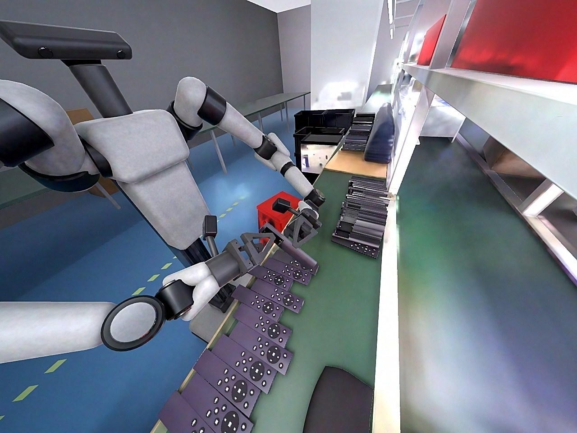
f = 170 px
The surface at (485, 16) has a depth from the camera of 38.0 centimetres.
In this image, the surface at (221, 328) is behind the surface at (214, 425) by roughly 14.4 centimetres.
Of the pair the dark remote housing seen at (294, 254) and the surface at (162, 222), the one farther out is the surface at (162, 222).
